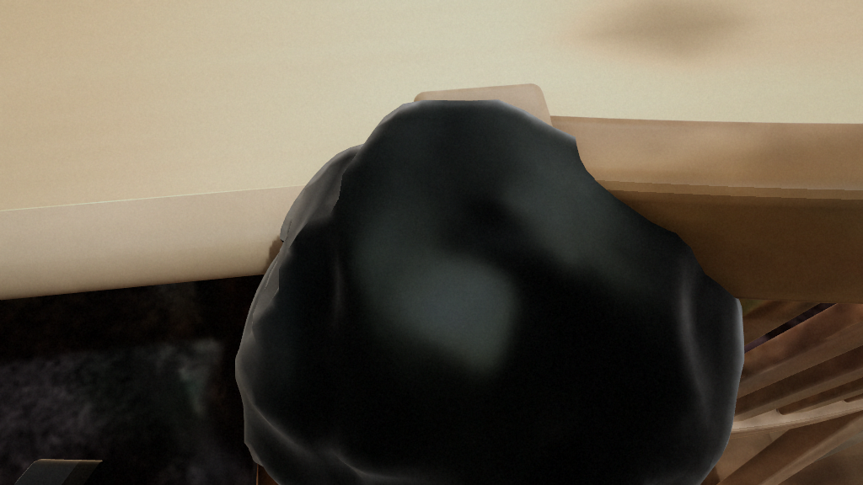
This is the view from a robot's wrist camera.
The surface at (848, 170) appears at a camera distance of thirteen centimetres.
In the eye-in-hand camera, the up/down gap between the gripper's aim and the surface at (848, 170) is three centimetres up.
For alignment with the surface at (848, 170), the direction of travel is right.
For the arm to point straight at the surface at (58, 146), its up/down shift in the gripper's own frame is one centimetre up.
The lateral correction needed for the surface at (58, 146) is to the left.
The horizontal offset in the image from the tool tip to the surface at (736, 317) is eight centimetres to the right.
